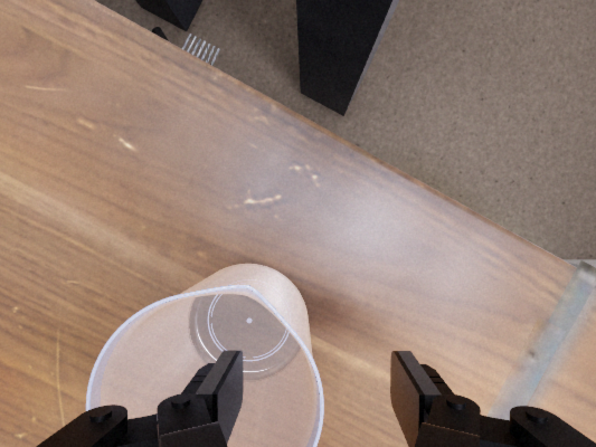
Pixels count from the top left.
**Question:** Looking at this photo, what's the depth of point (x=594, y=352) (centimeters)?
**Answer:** 21.6 centimetres

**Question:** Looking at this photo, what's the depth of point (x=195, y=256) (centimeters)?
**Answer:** 21.8 centimetres

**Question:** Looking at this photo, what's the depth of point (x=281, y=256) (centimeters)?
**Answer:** 21.7 centimetres

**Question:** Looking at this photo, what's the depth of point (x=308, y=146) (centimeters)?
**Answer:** 21.4 centimetres

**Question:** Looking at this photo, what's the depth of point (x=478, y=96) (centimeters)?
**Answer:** 106.2 centimetres

